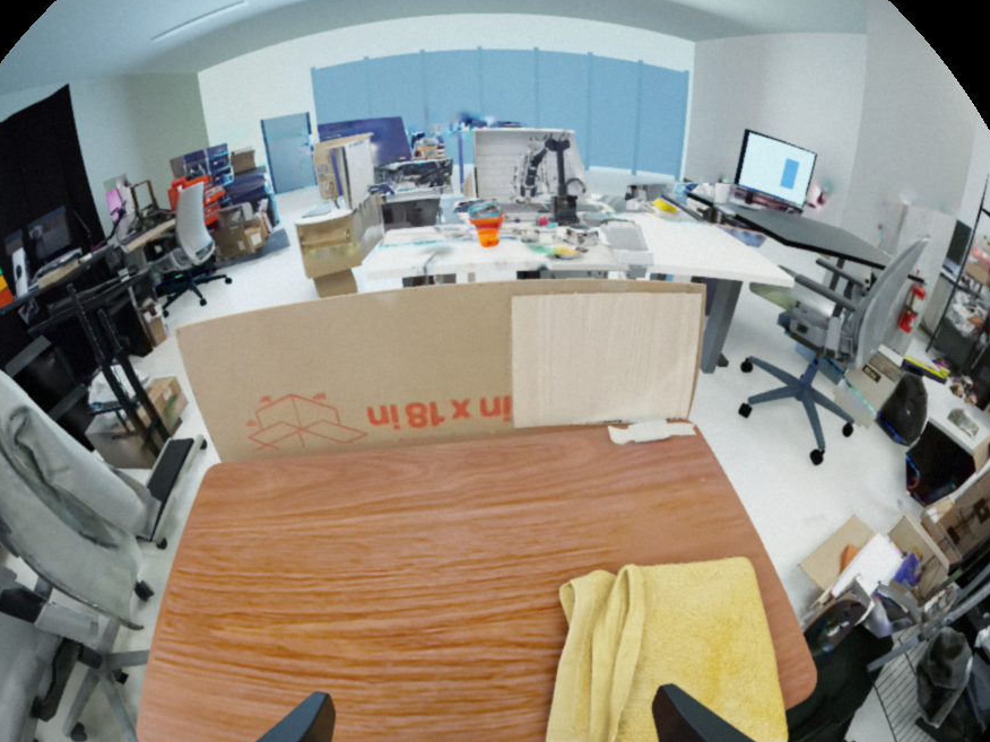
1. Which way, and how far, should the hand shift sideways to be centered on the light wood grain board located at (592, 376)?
4.9 inches to the right
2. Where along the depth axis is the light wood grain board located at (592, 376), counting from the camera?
Approx. 16.8 inches
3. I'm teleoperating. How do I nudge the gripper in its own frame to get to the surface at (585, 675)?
3.0 inches to the right, 5.4 inches down and 5.4 inches forward
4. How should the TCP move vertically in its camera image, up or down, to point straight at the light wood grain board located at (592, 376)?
Up
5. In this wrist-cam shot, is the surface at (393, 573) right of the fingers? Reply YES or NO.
NO
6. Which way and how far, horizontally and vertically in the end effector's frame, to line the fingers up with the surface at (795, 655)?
10.6 inches to the right and 5.9 inches down
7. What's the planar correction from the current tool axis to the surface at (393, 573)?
2.9 inches to the left and 4.0 inches down
